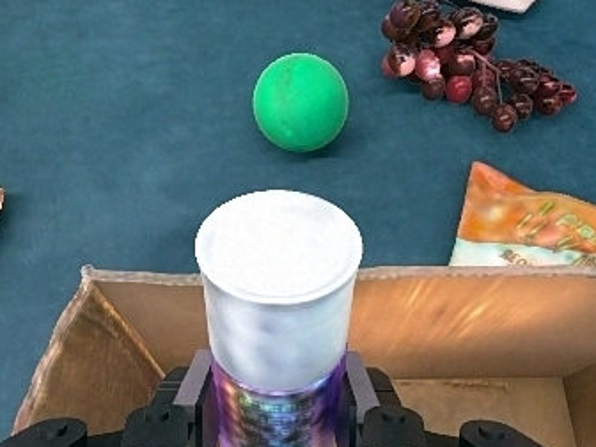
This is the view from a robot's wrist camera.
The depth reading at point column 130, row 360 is 215 millimetres.
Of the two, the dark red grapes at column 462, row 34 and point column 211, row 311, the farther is the dark red grapes at column 462, row 34.
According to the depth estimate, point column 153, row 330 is 213 millimetres from the camera.
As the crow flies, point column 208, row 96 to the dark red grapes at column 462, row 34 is 184 millimetres.
